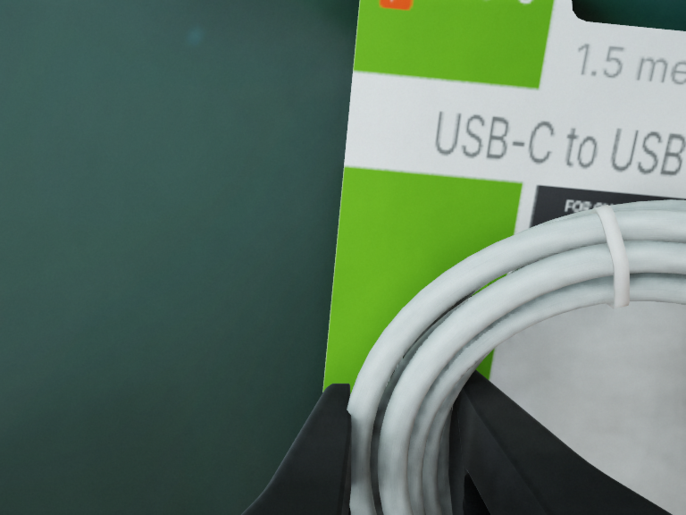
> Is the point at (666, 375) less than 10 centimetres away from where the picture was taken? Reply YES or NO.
NO
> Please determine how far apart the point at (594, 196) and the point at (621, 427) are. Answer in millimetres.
47 millimetres
